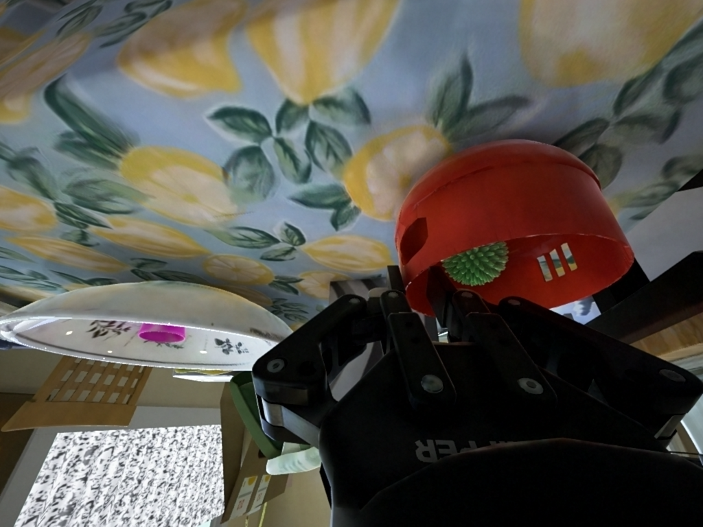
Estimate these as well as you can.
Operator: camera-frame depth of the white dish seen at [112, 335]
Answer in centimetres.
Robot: 39.8
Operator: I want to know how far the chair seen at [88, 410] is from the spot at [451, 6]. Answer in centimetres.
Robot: 162.0
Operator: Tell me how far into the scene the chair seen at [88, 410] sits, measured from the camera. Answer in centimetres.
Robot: 107.2
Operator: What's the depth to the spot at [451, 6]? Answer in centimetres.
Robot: 10.2
